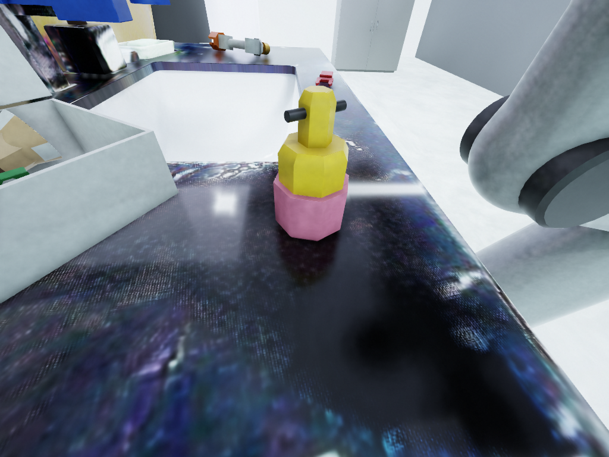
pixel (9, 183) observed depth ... 99 mm.
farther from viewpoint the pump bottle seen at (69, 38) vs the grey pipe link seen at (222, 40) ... The grey pipe link.
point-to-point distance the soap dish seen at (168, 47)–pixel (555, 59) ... 710 mm.
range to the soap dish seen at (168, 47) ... 562 mm.
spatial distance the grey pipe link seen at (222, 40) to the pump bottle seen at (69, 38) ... 323 mm.
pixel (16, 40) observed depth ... 290 mm.
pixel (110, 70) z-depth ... 413 mm.
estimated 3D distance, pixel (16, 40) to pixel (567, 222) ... 681 mm.
